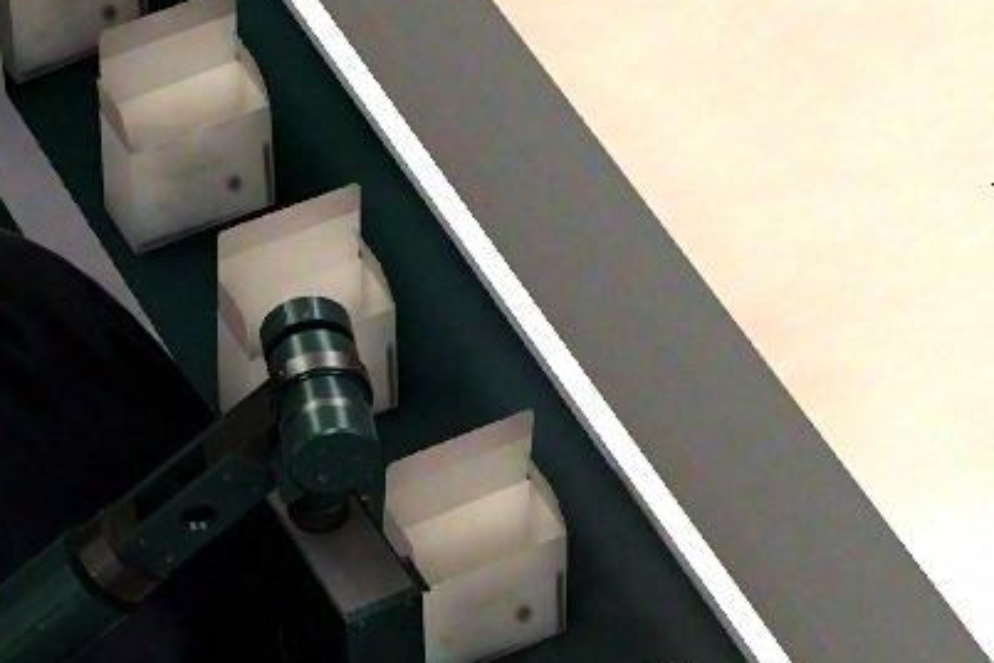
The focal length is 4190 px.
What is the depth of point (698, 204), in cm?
211.5
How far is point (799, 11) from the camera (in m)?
2.21
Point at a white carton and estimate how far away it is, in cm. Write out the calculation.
Position in the image: (157, 82)
Opposite edges: (101, 146), (266, 94)
Span in the image = sqrt((266 - 101)^2 + (146 - 94)^2) = 173 px
True span: about 11.4 cm
Distance = focal length * true span / span in the image = 4190 * 11.4 / 173 = 276.1 cm
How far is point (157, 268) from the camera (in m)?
2.78
